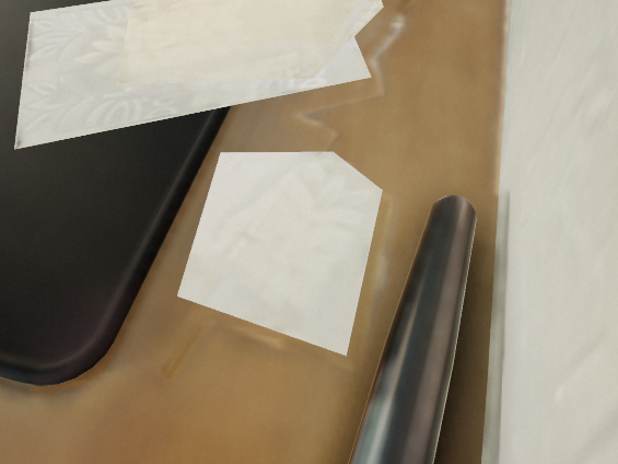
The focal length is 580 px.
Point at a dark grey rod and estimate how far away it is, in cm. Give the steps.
Pixel: (421, 366)
Edges: (384, 342), (453, 363)
Span in pixels = √((453 − 384)² + (363 − 342)²) = 72 px
Real span ≈ 1.4 cm
Depth = focal length × real span / span in pixels = 580 × 1.4 / 72 = 11.3 cm
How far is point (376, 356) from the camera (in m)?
0.13
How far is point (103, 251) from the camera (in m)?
0.14
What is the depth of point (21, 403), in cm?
12.3
